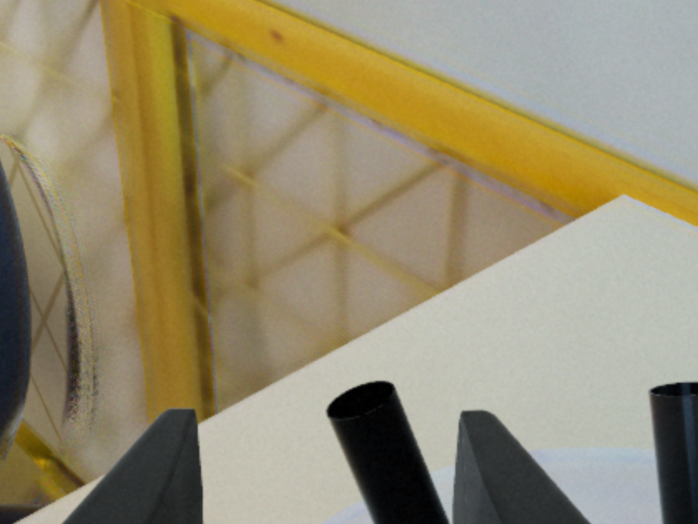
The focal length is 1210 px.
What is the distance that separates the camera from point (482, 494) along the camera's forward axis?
98mm

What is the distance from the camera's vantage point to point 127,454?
0.102 m

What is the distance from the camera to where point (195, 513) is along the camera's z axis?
115mm

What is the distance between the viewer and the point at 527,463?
3.98 inches

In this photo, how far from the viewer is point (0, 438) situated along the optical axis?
2.696ft

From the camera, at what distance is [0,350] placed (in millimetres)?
787
